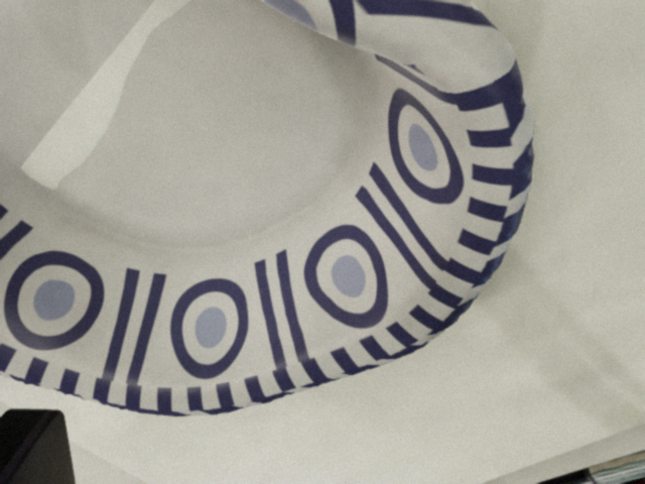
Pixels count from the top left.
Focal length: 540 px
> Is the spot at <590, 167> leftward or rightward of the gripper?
right
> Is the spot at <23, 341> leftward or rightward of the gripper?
left
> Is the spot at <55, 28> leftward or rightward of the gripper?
left
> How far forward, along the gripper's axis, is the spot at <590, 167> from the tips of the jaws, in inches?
around 1.8 in
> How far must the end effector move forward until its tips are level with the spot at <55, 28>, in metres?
around 0.049 m
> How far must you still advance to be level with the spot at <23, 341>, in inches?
around 1.6 in
